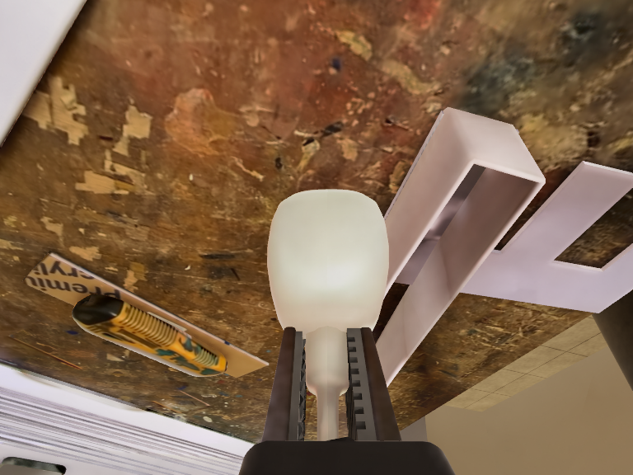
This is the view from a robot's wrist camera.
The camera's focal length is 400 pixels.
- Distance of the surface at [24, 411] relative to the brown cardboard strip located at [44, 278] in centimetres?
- Approx. 27.1 centimeters.
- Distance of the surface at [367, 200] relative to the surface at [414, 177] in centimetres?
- Approx. 7.6 centimeters.
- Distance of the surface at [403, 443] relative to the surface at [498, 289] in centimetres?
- Approx. 29.2 centimeters.
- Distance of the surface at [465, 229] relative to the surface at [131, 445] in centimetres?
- Approx. 54.5 centimeters.
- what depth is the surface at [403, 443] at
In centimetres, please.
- Approx. 4.6 centimeters.
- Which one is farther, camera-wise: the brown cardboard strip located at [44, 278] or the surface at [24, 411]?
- The surface at [24, 411].
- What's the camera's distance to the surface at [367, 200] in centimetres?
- Approx. 15.4 centimeters.
